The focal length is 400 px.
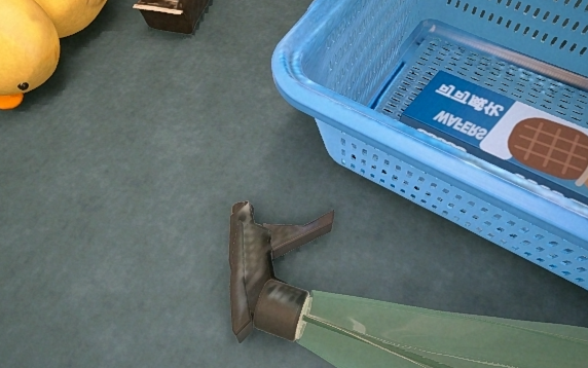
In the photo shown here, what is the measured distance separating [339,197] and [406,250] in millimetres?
58

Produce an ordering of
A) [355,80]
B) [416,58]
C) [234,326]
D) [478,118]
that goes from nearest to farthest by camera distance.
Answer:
[234,326], [478,118], [355,80], [416,58]

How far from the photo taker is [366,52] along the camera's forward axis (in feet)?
0.98

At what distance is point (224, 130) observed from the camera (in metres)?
0.32

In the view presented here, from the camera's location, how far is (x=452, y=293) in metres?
0.26

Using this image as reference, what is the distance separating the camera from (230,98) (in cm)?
34.1

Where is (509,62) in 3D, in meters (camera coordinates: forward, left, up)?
(0.361, -0.193, 0.109)

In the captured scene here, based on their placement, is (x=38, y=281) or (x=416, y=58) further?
(x=416, y=58)

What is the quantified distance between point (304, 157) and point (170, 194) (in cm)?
10.5

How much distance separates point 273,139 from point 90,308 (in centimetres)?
17.4

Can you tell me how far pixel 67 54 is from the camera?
367mm

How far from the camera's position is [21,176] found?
0.973ft

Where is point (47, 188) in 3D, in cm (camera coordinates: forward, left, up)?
(29.1, 18.3, -0.3)

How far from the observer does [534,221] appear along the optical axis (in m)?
0.17

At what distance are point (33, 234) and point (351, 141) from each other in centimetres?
22.5

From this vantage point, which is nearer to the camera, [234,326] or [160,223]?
[234,326]

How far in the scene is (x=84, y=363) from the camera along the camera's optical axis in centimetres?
23.0
